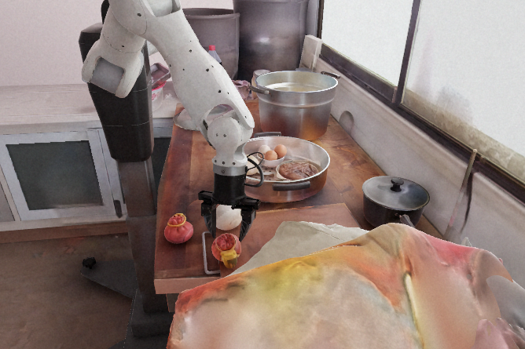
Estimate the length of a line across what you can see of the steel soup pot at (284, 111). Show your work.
True size ≈ 30.9 cm
Edges: (258, 104), (331, 106)
Size in pixels = √((331 − 258)² + (106 − 104)²) = 73 px
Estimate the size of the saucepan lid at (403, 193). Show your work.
True size ≈ 18.4 cm
Edges: (362, 188), (429, 197)
Size in pixels = √((429 − 362)² + (197 − 188)²) = 68 px
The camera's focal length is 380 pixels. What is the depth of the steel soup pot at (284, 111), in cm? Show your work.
Distance = focal length × true size / size in pixels = 380 × 30.9 / 73 = 160.8 cm
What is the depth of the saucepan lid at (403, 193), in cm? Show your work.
Distance = focal length × true size / size in pixels = 380 × 18.4 / 68 = 102.8 cm
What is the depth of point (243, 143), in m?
0.860
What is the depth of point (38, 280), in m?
1.973
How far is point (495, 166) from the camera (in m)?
0.865
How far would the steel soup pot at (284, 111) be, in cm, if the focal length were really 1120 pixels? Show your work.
Distance = focal length × true size / size in pixels = 1120 × 30.9 / 73 = 474.1 cm
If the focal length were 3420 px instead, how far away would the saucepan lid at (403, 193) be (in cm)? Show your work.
Distance = focal length × true size / size in pixels = 3420 × 18.4 / 68 = 925.4 cm
